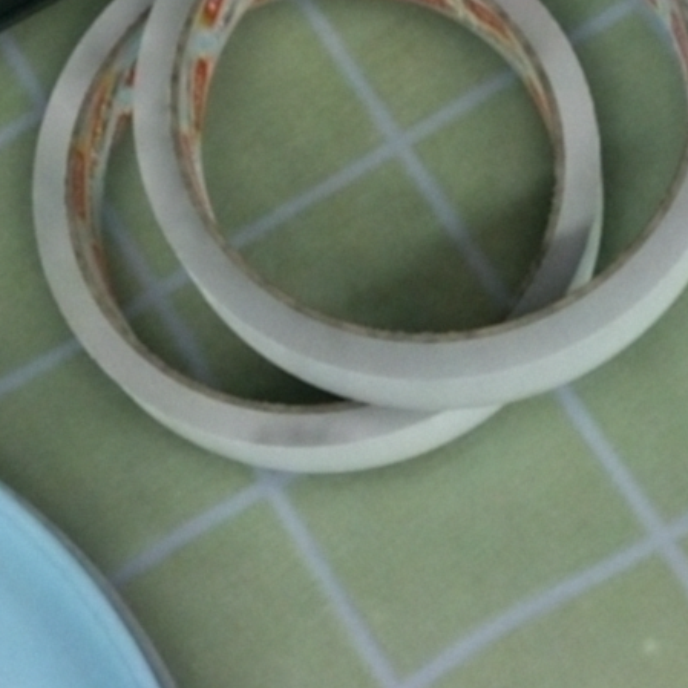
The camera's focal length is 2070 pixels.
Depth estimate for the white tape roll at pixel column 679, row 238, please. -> 29.7 cm
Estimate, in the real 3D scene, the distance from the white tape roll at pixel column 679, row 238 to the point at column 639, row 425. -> 4.1 cm
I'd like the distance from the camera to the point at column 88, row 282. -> 32.7 cm
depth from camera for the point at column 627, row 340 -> 30.9 cm
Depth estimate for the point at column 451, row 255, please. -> 33.9 cm
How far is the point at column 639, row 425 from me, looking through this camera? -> 32.7 cm
